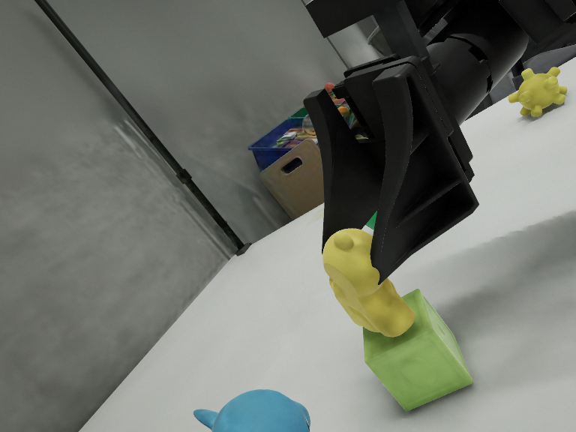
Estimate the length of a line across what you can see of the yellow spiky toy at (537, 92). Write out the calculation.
Real span: about 6.3 cm
Opposite edges: (525, 69), (546, 107)
Apparent span = sqrt((546 - 525)^2 + (107 - 69)^2) = 43 px
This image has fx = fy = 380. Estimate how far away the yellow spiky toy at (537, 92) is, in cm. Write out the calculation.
Depth = focal length * real span / apparent span = 380 * 6.3 / 43 = 55.7 cm
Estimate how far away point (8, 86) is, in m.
0.97
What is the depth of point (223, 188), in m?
1.53
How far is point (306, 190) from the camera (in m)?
1.44
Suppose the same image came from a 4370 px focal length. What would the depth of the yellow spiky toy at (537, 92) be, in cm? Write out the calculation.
Depth = focal length * real span / apparent span = 4370 * 6.3 / 43 = 640.3 cm
